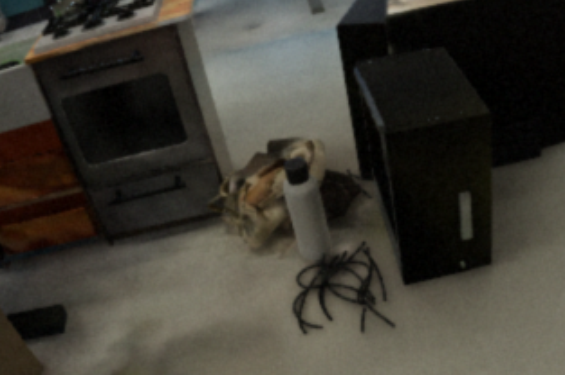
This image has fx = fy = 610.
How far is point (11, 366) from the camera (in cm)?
107.2
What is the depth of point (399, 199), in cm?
115.7
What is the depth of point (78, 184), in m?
1.426
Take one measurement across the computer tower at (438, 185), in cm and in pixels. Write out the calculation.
Actual size ≈ 49.3 cm
Endpoints: (414, 50), (454, 273)
Size in the image = √((454 - 414)² + (273 - 50)²) = 227 px
